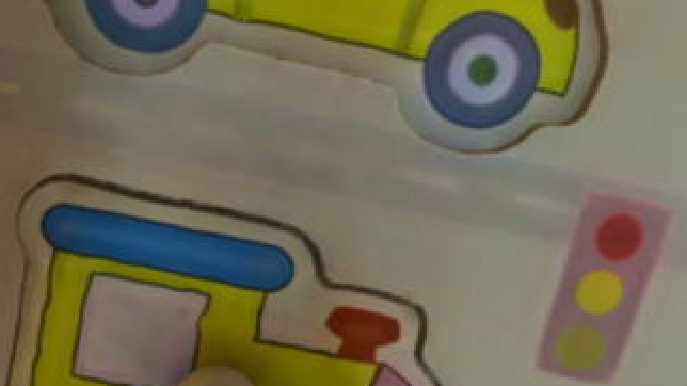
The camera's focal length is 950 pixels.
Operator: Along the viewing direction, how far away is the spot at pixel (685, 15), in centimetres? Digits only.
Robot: 13.7
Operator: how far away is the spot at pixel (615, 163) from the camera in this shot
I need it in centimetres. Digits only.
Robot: 14.0
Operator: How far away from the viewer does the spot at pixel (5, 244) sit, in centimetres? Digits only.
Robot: 13.0
